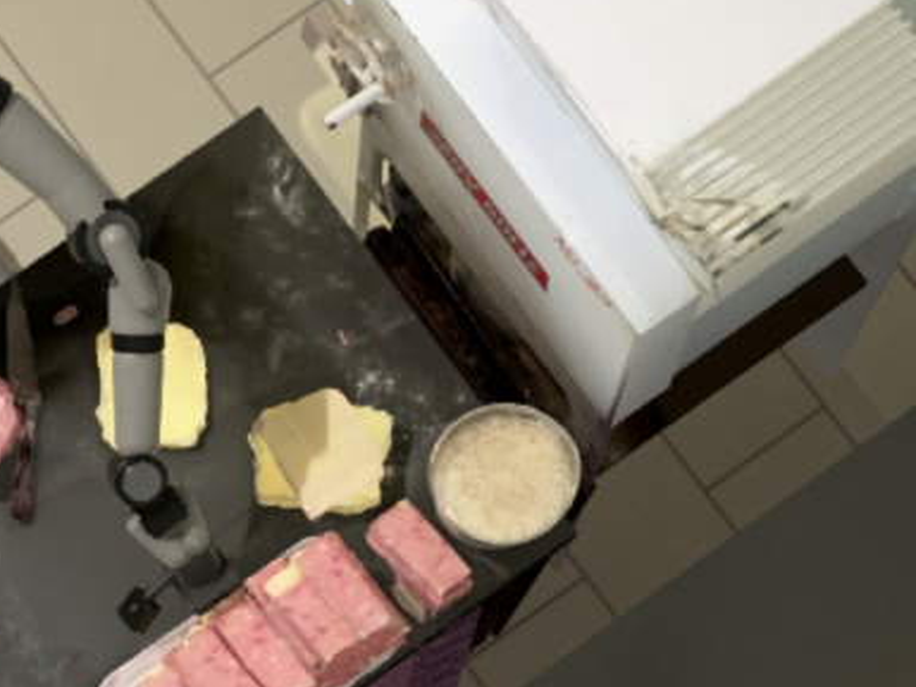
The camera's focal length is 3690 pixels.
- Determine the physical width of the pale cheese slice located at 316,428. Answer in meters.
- About 0.11 m
